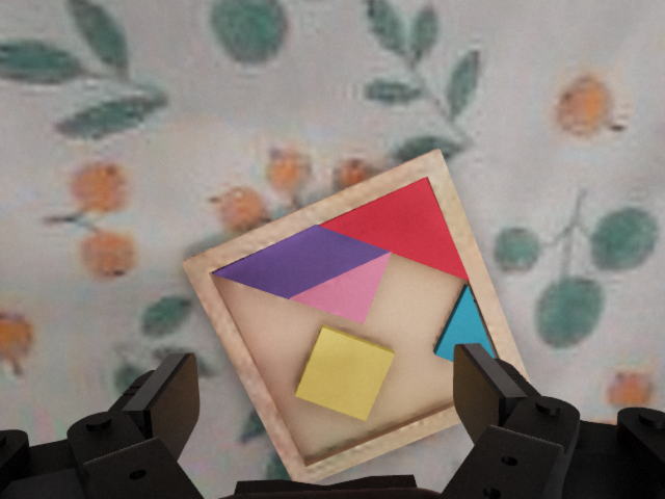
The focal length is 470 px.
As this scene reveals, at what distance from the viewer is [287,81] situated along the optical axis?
7.72 inches

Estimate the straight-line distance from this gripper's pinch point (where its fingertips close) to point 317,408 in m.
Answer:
0.080

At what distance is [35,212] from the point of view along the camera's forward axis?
0.668 feet

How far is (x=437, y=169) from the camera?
0.197 m

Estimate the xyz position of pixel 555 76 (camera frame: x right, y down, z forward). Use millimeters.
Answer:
(94, -73, 198)

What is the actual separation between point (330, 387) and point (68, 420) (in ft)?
0.412

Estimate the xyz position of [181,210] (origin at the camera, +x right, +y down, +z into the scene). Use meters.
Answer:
(-0.066, -0.017, 0.205)

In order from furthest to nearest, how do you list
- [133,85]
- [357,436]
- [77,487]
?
[357,436], [133,85], [77,487]

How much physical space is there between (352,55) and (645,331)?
18.3 cm

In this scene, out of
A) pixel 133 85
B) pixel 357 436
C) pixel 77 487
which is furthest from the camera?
pixel 357 436

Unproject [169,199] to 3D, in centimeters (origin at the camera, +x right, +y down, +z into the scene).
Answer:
(-7.1, -2.2, 20.4)

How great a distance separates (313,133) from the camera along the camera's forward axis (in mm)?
200

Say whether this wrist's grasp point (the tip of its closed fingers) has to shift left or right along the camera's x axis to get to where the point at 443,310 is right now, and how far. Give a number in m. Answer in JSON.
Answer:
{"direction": "right", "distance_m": 0.052}

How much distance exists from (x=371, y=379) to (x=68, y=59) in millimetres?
187

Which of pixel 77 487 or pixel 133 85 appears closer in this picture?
pixel 77 487

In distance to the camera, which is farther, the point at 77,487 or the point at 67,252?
the point at 67,252

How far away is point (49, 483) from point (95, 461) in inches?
0.91

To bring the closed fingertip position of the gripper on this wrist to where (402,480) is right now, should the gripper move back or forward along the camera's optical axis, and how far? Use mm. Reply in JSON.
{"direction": "back", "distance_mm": 67}

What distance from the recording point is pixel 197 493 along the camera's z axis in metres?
0.069

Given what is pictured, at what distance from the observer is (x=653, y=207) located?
20.9 cm

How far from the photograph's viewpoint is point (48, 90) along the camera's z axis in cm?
19.5

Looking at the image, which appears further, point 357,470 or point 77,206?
point 357,470

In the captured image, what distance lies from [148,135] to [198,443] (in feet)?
0.472

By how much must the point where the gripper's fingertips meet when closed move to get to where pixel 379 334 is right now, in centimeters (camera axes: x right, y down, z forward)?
(2.4, 0.0, 6.5)

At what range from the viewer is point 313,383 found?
21.2 cm

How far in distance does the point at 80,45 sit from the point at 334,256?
0.444ft

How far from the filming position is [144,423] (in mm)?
106
